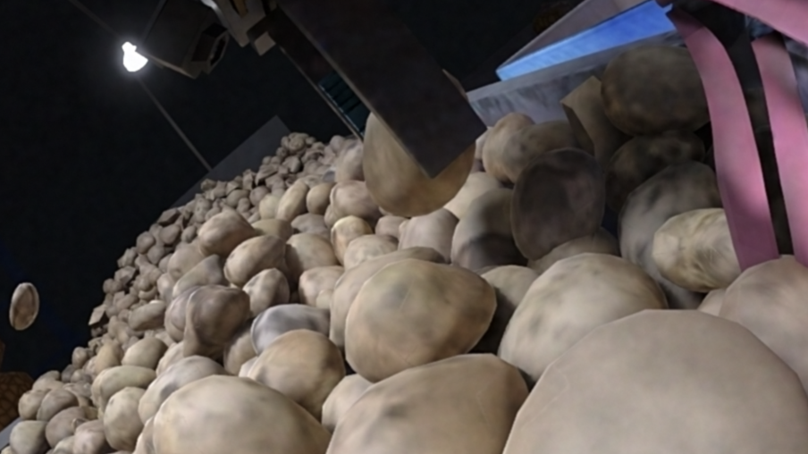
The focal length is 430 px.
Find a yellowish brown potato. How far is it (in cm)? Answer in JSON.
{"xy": [400, 295], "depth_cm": 11.4}
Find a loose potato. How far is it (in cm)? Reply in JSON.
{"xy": [206, 431], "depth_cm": 9.7}
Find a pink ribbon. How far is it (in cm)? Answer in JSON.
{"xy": [748, 175], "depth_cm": 7.1}
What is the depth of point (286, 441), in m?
0.100
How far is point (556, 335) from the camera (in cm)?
9.2
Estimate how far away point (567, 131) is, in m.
0.220
